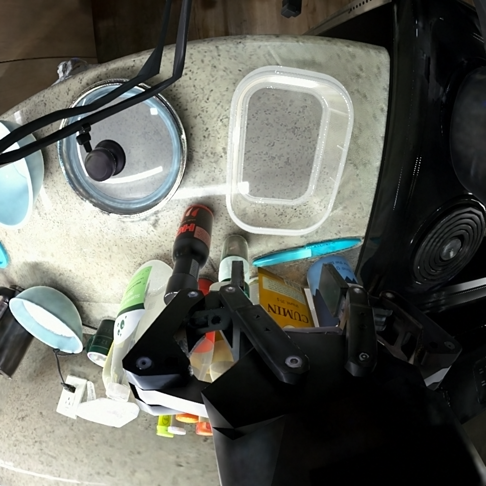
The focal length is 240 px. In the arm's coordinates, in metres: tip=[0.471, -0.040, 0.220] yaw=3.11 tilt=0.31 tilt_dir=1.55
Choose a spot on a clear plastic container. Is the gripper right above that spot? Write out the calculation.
Clear plastic container: pixel (268, 129)
Spot straight below the gripper: (263, 176)
Gap right in the image ~ 0.002 m
Gap up in the image ~ 0.064 m
Image right, in the arm's axes = (cos(yaw), sin(yaw)) = (cos(3.11), sin(3.11)) = (-1.000, 0.032)
Image up, in the arm's axes = (-sin(yaw), cos(yaw)) = (-0.032, -1.000)
Move = gap right * image right + gap up * image up = 0.002 * (-1.000, 0.032) + 0.064 * (-0.032, -1.000) = (-0.004, -0.064) m
New position = tip + move = (0.471, -0.040) + (-0.004, -0.064) = (0.467, -0.104) m
Length of the move = sqrt((-0.004)**2 + (-0.064)**2) = 0.064 m
Lined up (within 0.02 m)? 0.064 >= 0.02, so no
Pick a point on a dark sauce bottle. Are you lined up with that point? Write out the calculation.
Dark sauce bottle: pixel (200, 229)
Spot straight below the gripper: (263, 176)
Gap right in the image ~ -0.076 m
Gap up in the image ~ -0.050 m
Image right, in the arm's axes = (cos(yaw), sin(yaw)) = (cos(3.11), sin(3.11)) = (-1.000, 0.032)
Image up, in the arm's axes = (-sin(yaw), cos(yaw)) = (-0.032, -1.000)
Move = gap right * image right + gap up * image up = -0.076 * (-1.000, 0.032) + (-0.050) * (-0.032, -1.000) = (0.078, 0.048) m
New position = tip + move = (0.471, -0.040) + (0.078, 0.048) = (0.549, 0.008) m
Length of the move = sqrt(0.078**2 + 0.048**2) = 0.092 m
Lined up (within 0.02 m)? 0.092 >= 0.02, so no
